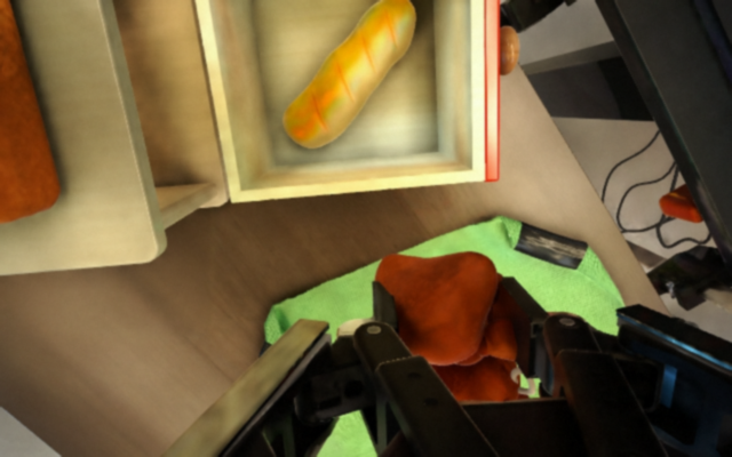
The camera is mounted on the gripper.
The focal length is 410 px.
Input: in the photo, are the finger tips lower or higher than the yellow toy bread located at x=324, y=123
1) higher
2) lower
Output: 2
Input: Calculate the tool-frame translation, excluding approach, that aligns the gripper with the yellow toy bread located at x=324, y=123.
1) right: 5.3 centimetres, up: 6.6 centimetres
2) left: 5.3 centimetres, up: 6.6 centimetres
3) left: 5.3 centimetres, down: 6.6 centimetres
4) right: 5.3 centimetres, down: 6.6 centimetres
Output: 2
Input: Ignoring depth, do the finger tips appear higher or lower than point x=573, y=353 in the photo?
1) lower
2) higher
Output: 2
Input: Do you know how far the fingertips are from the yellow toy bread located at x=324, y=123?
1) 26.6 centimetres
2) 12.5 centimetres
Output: 2
